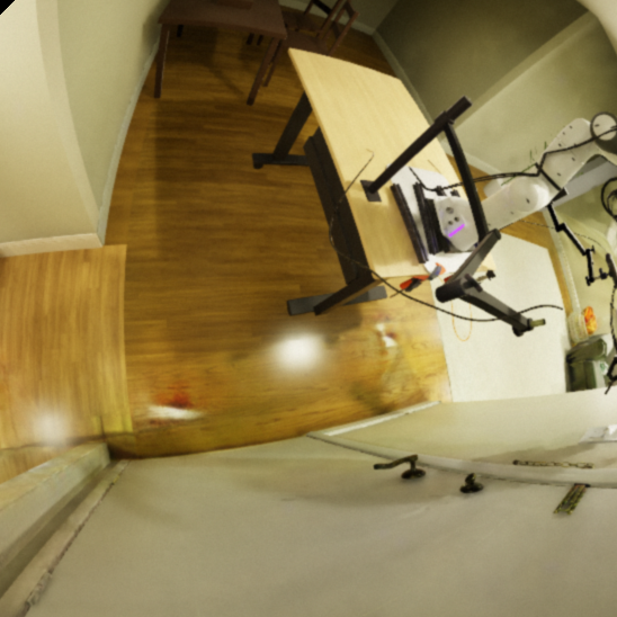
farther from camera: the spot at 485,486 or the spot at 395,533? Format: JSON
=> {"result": "spot at 485,486"}
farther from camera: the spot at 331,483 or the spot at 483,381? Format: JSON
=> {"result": "spot at 483,381"}
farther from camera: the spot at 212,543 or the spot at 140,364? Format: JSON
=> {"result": "spot at 140,364"}
